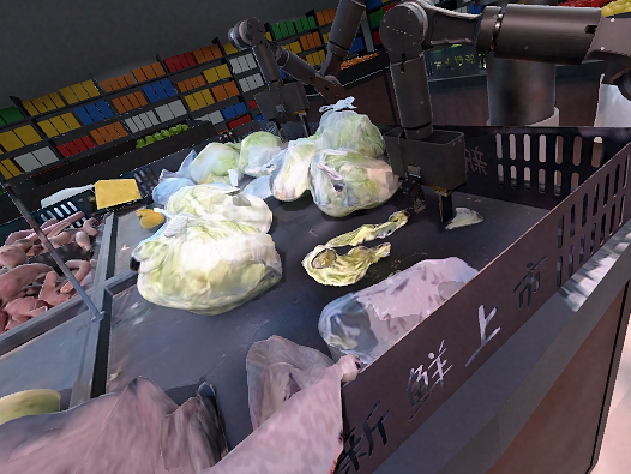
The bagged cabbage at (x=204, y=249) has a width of 0.165 m.
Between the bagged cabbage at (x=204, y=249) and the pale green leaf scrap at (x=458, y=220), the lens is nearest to the bagged cabbage.
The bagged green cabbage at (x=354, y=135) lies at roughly 0.745 m from the camera.
